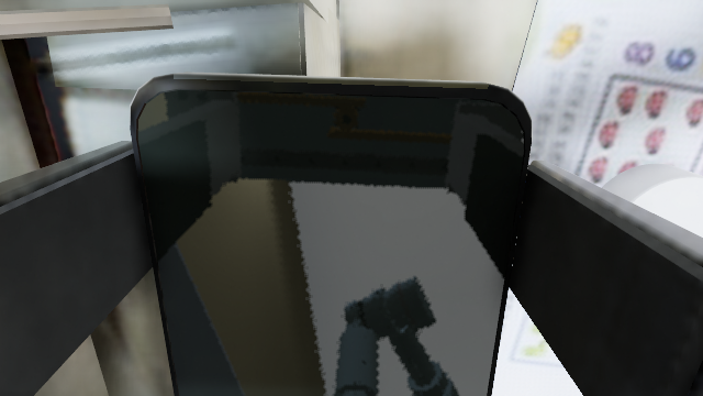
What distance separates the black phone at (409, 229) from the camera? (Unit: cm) around 8.8 centimeters
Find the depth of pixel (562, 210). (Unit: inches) around 2.8 inches
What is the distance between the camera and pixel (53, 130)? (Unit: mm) around 99 millimeters
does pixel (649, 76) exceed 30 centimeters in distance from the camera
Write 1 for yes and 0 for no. 0
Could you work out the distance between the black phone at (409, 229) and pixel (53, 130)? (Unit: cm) around 9.1 centimeters
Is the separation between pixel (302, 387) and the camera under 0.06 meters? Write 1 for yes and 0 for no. 0
